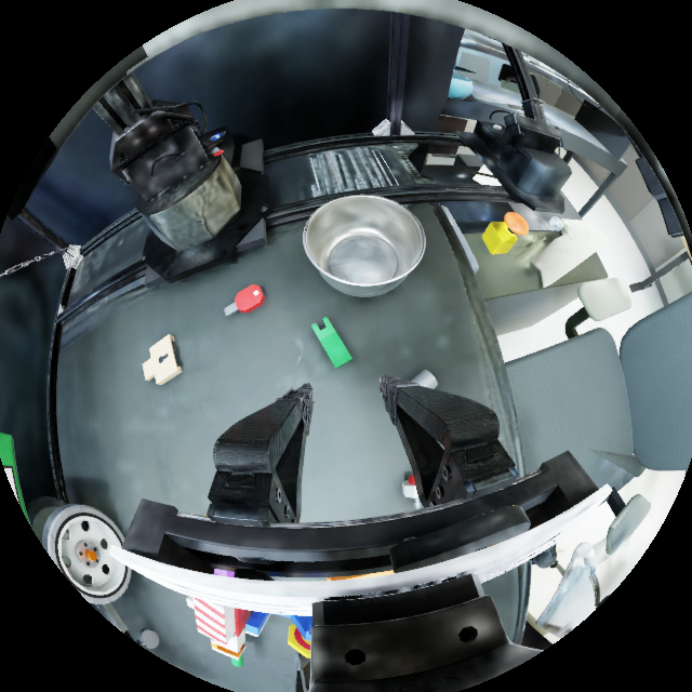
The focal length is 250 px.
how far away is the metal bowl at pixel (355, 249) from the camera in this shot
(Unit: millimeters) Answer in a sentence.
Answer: The distance from the camera to the metal bowl at pixel (355, 249) is 273 millimeters.
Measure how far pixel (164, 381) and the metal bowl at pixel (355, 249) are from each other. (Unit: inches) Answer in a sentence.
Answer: distance from pixel (164, 381) to the metal bowl at pixel (355, 249) is roughly 10.7 inches
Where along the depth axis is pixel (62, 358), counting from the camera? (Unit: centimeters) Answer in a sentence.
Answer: Pixel (62, 358) is at a depth of 26.2 centimeters.
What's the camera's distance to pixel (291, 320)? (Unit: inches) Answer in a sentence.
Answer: Pixel (291, 320) sits 10.0 inches from the camera.
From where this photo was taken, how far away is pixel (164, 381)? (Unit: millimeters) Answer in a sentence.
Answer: The camera sees pixel (164, 381) at a depth of 238 millimeters.
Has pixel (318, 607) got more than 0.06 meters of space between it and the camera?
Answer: no
